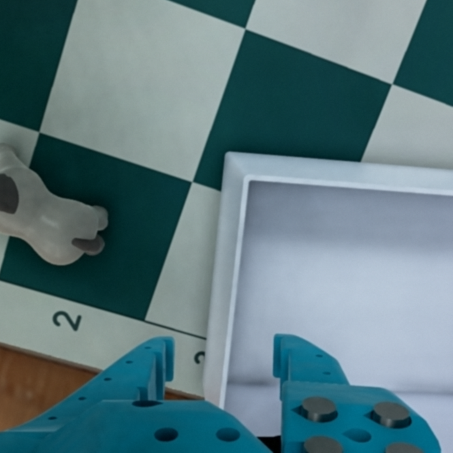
Input: What is the up/down distance the TCP must travel in the tool frame to align with the grey toy horse? (in centimeters)
Output: up: 2.8
Input: lateral/vertical alignment correction for the spot at (25, 93)
(in centimeters)
Output: left: 7.0, up: 7.0
Input: Which horizontal and vertical shift centers the end effector on the spot at (290, 179)? (in centimeters)
Output: right: 1.7, up: 4.5
Input: Ignoring left-right and up-down, how far ahead of the fingers along the approach axis is the grey toy horse? (in centimeters)
Output: 1.5
Input: Aligning with the spot at (396, 153). Lateral correction? Vertical correction? (in centimeters)
Output: right: 6.4, up: 4.8
Input: My fingers vs the grey toy horse: how far apart, left to right? (in centimeters)
Output: left: 4.8
